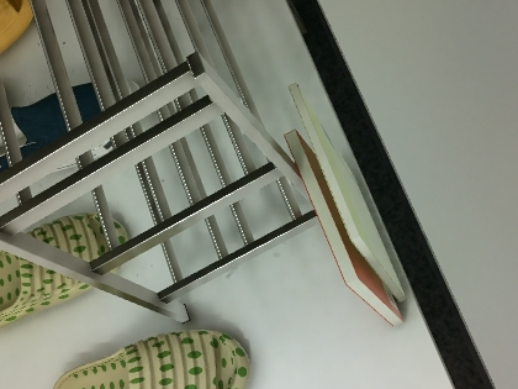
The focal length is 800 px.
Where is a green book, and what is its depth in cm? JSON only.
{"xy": [324, 148], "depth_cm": 69.8}
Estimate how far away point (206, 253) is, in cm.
97.0
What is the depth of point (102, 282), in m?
0.77
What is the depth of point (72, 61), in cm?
114.5
